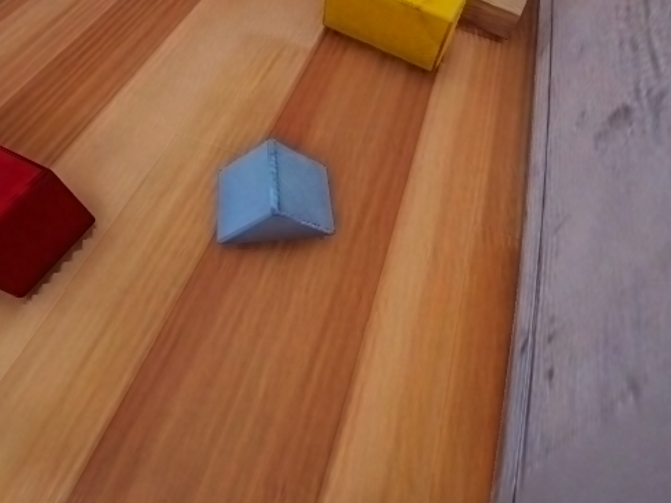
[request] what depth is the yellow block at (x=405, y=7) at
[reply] 156 mm
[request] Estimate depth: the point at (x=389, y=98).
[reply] 171 mm
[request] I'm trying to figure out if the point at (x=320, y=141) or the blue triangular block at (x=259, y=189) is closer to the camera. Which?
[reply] the blue triangular block at (x=259, y=189)
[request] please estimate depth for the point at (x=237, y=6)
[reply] 185 mm
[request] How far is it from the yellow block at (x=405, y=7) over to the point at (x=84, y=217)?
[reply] 145 mm
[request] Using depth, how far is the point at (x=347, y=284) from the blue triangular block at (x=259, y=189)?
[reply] 43 mm
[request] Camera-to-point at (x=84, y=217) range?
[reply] 130 mm
